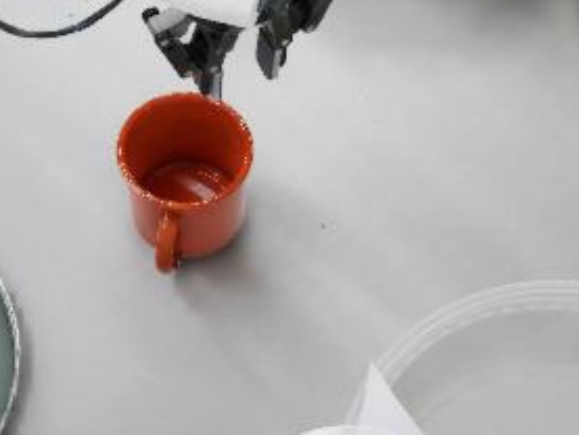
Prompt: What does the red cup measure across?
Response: 0.09 m.

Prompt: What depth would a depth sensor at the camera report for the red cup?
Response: 1.73 m.

